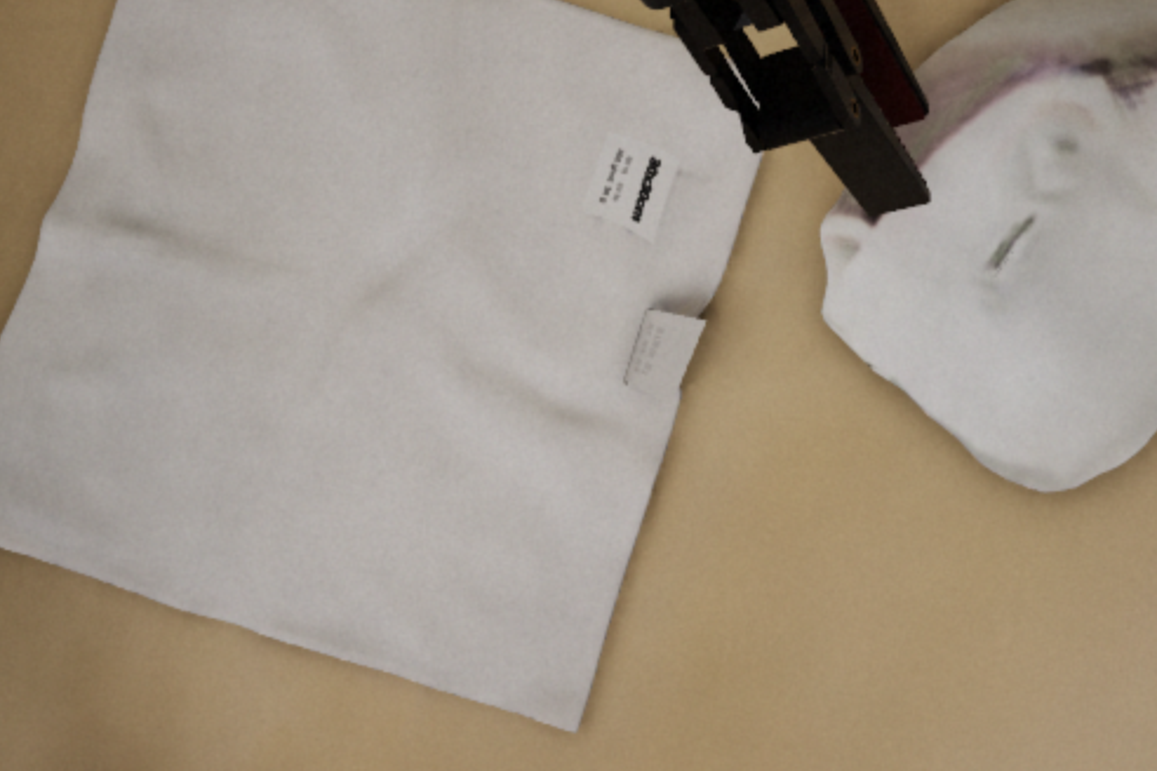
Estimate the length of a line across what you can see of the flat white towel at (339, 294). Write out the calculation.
Physical size ≈ 30.1 cm
Opposite edges: (51, 202), (679, 403)
Apparent size = √((679 − 51)² + (403 − 202)²) = 659 px
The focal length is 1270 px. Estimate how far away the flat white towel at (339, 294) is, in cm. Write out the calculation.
Depth = focal length × physical size / apparent size = 1270 × 30.1 / 659 = 58.0 cm
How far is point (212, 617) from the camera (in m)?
0.569
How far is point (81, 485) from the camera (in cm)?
57.6
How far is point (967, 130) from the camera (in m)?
0.505
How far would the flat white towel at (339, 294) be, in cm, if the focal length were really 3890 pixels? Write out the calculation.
Depth = focal length × physical size / apparent size = 3890 × 30.1 / 659 = 177.7 cm
